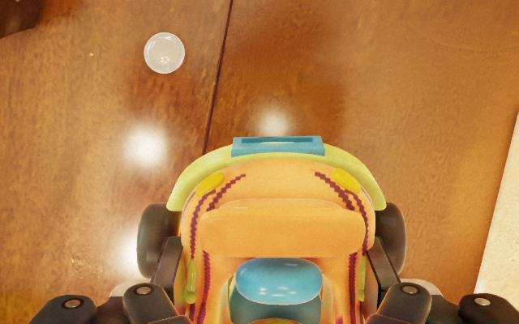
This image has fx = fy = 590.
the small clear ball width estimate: 0.019 metres.
